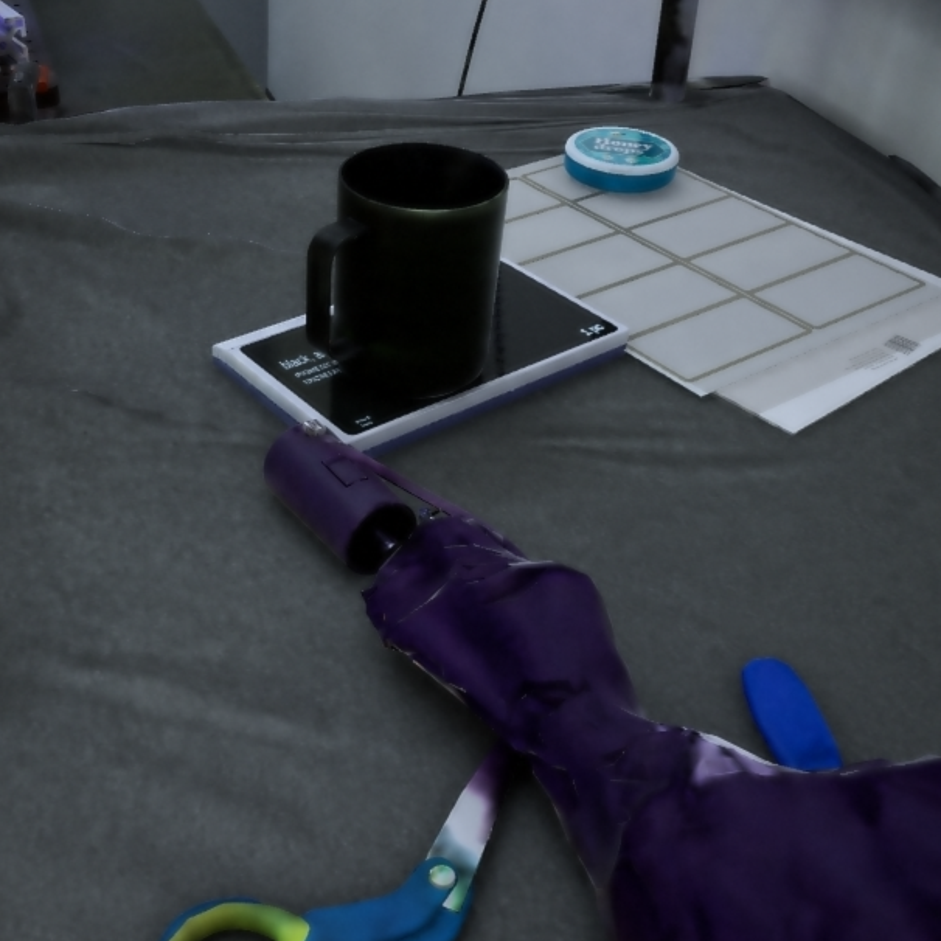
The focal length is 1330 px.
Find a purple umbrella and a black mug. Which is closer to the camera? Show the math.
Purple umbrella: pixel (833, 892), depth ≈ 36.5 cm
Black mug: pixel (418, 246), depth ≈ 60.6 cm
Compare the depths: 36.5 < 60.6
Closer to the camera: purple umbrella
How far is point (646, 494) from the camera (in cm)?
63.1
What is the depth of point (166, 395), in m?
0.694
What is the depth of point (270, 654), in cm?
53.7
